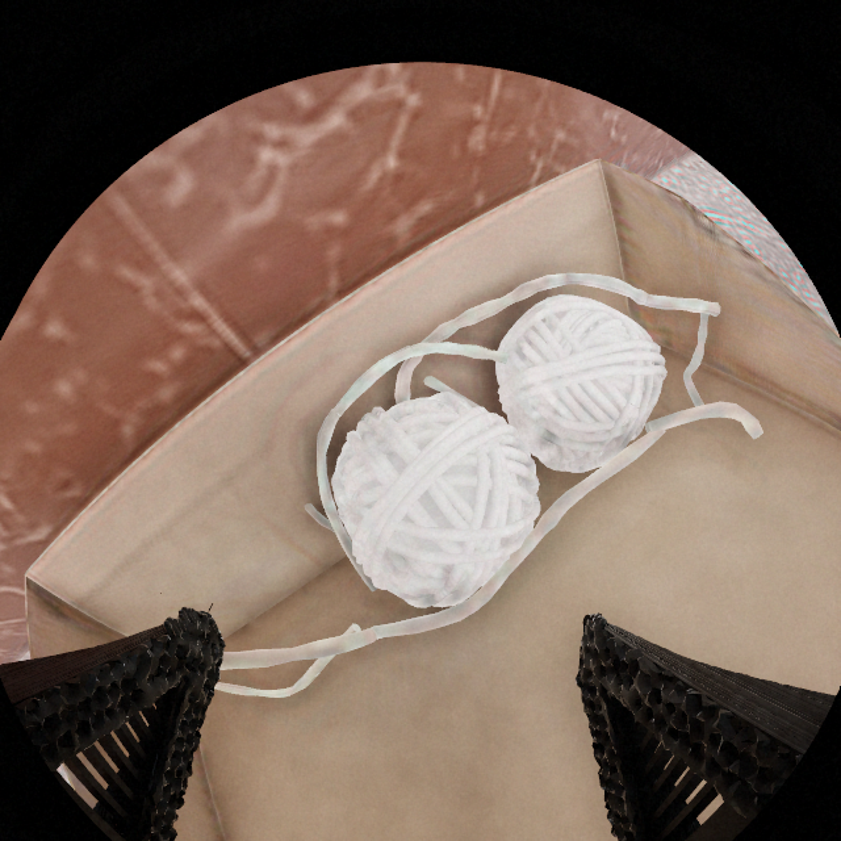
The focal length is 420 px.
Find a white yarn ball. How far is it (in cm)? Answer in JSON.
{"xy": [408, 513], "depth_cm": 12.0}
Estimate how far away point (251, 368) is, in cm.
13.8
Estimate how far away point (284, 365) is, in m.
0.143
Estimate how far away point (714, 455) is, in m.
0.151
